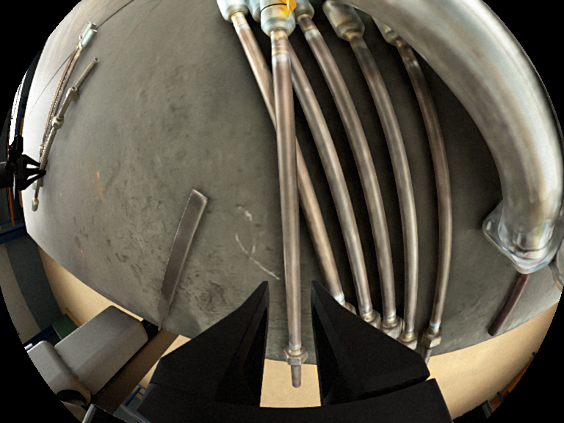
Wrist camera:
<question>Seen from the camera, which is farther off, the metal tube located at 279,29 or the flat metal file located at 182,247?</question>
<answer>the flat metal file</answer>
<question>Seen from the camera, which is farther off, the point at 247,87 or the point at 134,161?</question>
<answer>the point at 134,161</answer>
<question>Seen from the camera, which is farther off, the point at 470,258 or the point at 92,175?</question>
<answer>the point at 92,175</answer>
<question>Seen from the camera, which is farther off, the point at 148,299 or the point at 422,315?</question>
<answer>the point at 148,299</answer>
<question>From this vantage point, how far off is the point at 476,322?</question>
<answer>15.7 cm</answer>
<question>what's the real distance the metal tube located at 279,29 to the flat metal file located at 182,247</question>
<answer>22.2 cm</answer>
